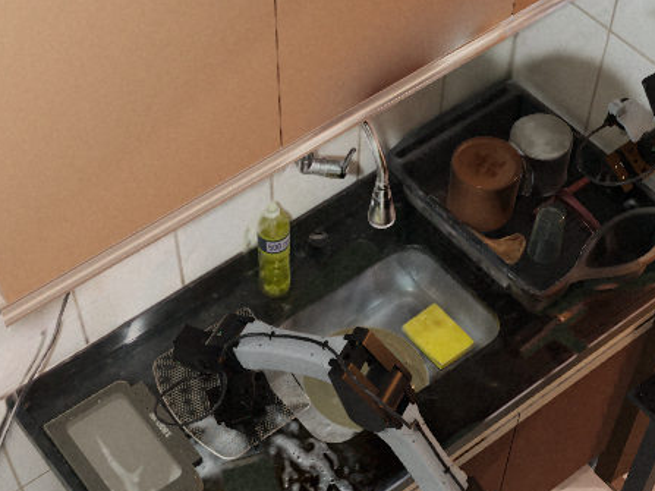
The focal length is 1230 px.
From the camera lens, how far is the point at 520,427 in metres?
2.416

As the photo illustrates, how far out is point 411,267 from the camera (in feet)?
7.927

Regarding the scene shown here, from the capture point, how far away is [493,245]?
225.1cm

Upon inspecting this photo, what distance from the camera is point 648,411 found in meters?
2.139

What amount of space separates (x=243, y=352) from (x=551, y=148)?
82.7cm

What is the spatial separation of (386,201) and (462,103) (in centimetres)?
58.0

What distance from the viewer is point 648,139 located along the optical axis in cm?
202.5

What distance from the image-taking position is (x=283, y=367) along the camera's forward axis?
179.8 cm

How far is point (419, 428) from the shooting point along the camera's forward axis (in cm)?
178.5

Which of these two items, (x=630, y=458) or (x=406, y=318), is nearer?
(x=406, y=318)

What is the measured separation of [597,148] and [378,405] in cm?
88.5

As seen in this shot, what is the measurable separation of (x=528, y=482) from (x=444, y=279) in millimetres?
605

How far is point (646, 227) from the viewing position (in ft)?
7.553

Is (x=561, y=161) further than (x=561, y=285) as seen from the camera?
Yes

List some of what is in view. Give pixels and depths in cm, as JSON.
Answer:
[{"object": "clear drinking glass", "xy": [550, 238], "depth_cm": 224.7}, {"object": "green detergent bottle", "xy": [276, 271], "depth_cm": 222.4}, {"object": "grey rectangular slab", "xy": [126, 444], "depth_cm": 205.7}, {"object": "brown container", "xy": [493, 175], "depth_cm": 227.0}, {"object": "yellow sponge", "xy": [431, 331], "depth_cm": 235.5}]

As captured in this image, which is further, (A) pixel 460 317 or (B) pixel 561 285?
(A) pixel 460 317

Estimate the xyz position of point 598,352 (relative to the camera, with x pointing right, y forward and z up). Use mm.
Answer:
(531, 2431, -210)

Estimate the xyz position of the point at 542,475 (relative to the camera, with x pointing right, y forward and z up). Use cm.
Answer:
(47.8, 273.4, -51.1)
